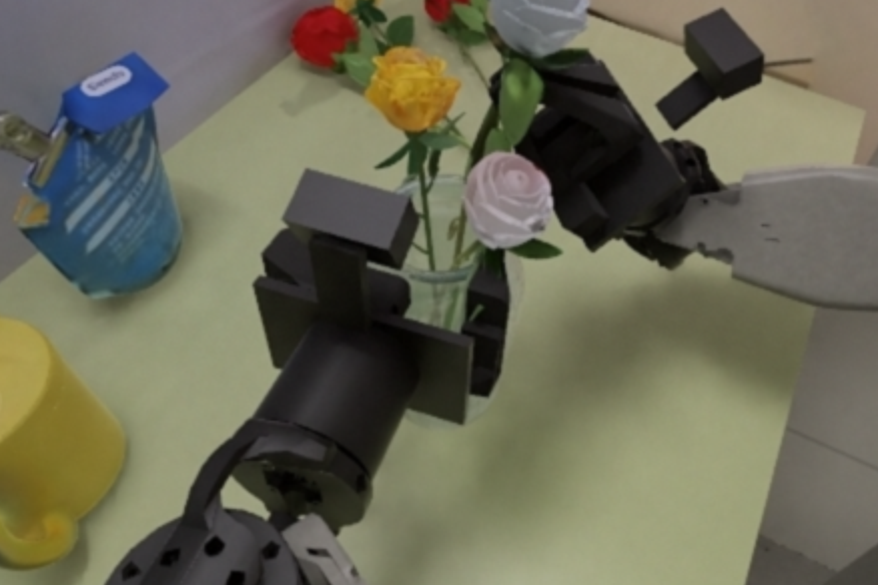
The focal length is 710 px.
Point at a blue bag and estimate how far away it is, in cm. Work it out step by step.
Location: (109, 181)
Edge pixels: (85, 80), (104, 296)
Size in the image = sqrt((104 - 85)**2 + (296 - 80)**2) = 217 px
Actual size ~ 16.5 cm
Depth = focal length * actual size / size in the image = 710 * 16.5 / 217 = 54.0 cm
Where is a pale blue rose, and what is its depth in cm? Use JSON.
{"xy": [538, 27], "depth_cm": 30.4}
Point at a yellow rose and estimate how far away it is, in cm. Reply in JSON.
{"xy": [403, 97], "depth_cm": 37.2}
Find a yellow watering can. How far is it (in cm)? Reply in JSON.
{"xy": [27, 467], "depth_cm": 39.8}
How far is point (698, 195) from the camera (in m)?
0.47
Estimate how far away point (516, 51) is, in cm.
33.1
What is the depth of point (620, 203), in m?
0.40
